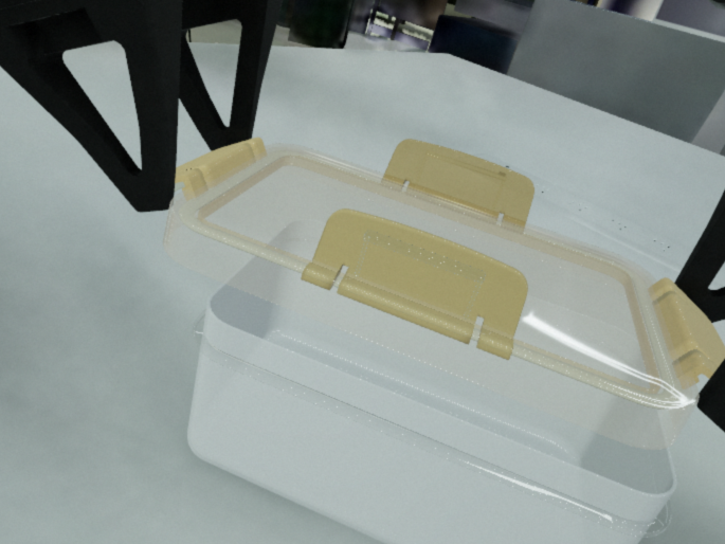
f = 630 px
What depth would a depth sensor at the camera report for the clear container lid seen at (384,256)? Use a full sentence.
Seen from the camera, the clear container lid seen at (384,256) lies at a depth of 187mm.
Does the spot at pixel (266,503) appear deeper in the image than the spot at pixel (503,131)?
No
Which one is closer to the lens, the spot at pixel (572,68) or the spot at pixel (102,521), in this image? Use a full sentence.
Of the two, the spot at pixel (572,68) and the spot at pixel (102,521), the one nearest the camera is the spot at pixel (102,521).
Where along the depth axis is the spot at pixel (714,76), counting from the camera? Use a full sentence.
Measured from the camera, the spot at pixel (714,76) is 1277mm away.
From where this photo was taken, how far away is the spot at pixel (568,64)? Use a full sentence.
In camera coordinates, the spot at pixel (568,64) has a depth of 1425mm.
